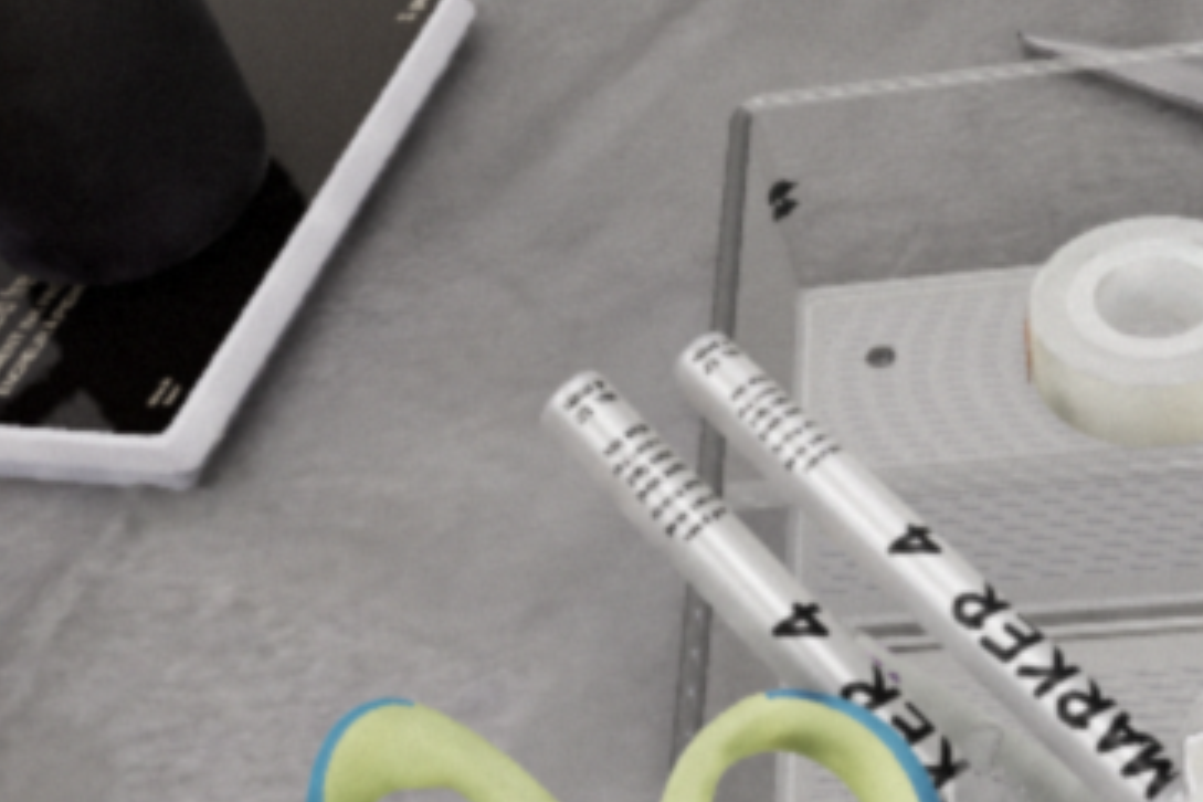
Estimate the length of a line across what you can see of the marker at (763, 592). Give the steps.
Actual size ≈ 1.3 cm
Endpoints: (729, 626), (787, 570)
Apparent size = √((787 − 729)² + (626 − 570)²) = 81 px
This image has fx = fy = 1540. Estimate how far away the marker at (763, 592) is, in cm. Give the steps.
Distance from the camera = focal length × actual size / apparent size = 1540 × 1.3 / 81 = 24.7 cm
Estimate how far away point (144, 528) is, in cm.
36.4
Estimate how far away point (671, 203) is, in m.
0.408
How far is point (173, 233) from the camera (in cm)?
38.2
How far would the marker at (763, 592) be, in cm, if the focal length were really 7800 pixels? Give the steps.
Distance from the camera = focal length × actual size / apparent size = 7800 × 1.3 / 81 = 125.2 cm
